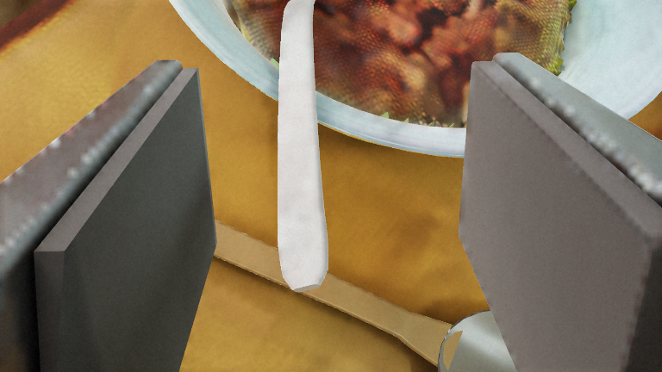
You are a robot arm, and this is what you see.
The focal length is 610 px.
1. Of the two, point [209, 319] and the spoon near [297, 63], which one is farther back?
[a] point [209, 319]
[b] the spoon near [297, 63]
a
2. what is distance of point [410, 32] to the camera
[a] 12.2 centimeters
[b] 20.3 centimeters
b
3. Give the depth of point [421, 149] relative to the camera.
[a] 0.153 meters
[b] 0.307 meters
a
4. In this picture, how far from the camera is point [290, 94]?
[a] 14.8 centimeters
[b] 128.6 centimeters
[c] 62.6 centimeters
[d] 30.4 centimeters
a
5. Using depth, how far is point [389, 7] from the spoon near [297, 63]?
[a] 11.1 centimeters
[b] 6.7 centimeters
b
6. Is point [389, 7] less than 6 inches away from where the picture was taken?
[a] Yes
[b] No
b
